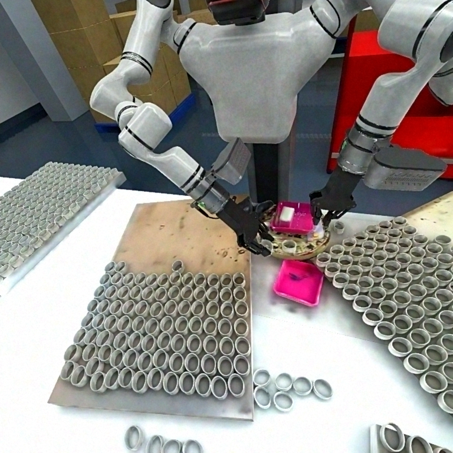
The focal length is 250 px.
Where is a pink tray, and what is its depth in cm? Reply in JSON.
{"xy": [285, 286], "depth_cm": 61.1}
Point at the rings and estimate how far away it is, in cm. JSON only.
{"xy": [394, 305], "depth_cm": 49.9}
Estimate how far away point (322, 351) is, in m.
0.505
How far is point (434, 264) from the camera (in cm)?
55.3
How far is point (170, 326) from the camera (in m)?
0.549
